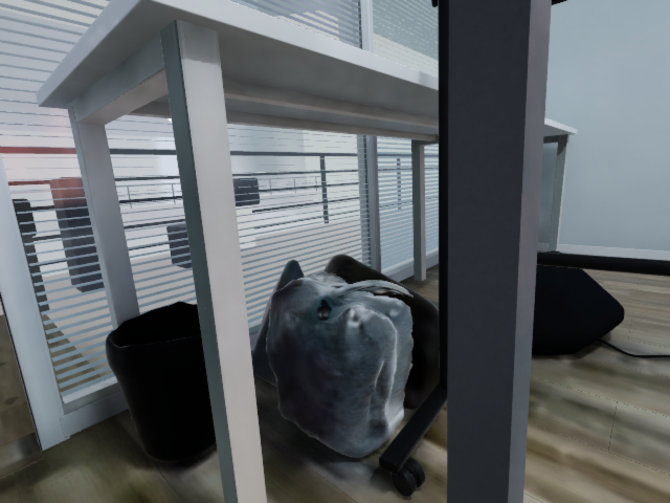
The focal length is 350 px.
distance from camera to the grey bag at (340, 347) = 607 mm
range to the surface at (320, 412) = 678 mm
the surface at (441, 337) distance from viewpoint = 782 mm
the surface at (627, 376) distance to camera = 925 mm
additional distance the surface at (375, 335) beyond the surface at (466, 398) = 297 mm
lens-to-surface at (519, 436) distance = 317 mm
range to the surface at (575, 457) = 680 mm
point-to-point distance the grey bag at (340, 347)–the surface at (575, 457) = 521 mm
